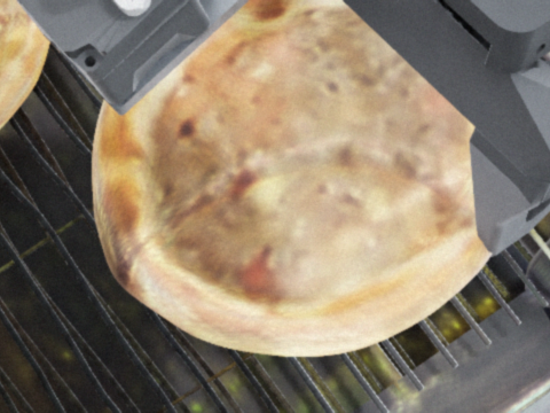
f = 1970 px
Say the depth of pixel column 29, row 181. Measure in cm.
66.5cm
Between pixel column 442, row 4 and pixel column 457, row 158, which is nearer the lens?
Pixel column 442, row 4
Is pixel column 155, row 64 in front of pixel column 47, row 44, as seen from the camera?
Yes
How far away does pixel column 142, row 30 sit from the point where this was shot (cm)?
35.7cm
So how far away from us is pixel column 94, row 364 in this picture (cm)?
63.9cm
